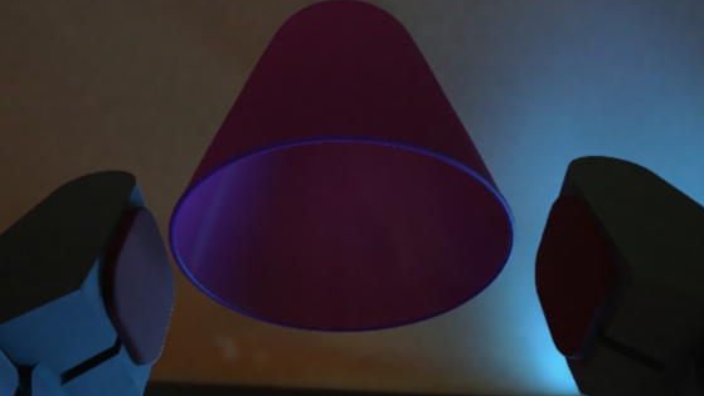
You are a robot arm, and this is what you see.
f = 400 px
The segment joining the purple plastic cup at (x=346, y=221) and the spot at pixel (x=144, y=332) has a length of 7.6 centimetres.
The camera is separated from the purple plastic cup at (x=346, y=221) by 14.5 centimetres.
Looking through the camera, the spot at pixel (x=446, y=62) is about 14.9 centimetres away.
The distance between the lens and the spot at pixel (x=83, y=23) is 13.5 centimetres.
